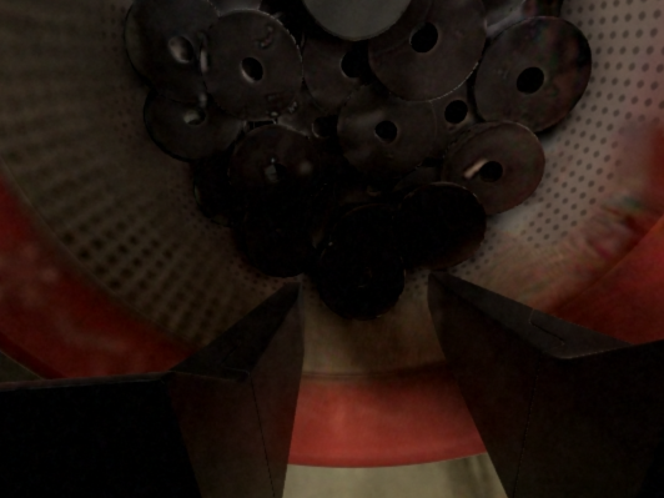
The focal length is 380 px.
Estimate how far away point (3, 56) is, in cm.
8.2
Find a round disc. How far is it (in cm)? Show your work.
Location: (335, 280)
Edges: (360, 230), (360, 320)
Span in pixels = 320 − 230 = 90 px
True span ≈ 3.1 cm
Depth = focal length × true span ÷ span in pixels = 380 × 3.1 ÷ 90 = 13.1 cm
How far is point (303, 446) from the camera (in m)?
0.11
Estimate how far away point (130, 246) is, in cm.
11.2
